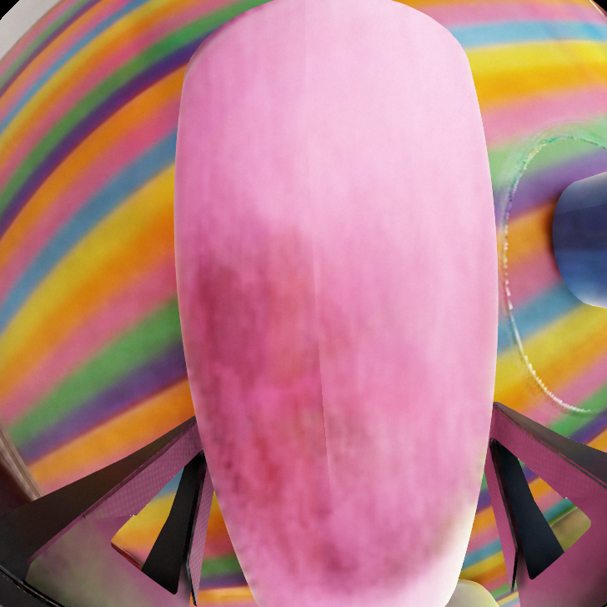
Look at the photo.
Query: Please estimate how far point (596, 328) lies from point (321, 423). I need it in inches.
Result: The distance is about 7 inches.
Query: What's the camera's distance to point (488, 72)? I need it in inches.
Result: Close to 5 inches.
Query: Which is the far one, point (596, 328) or point (321, 423)?
Result: Point (596, 328) is further.
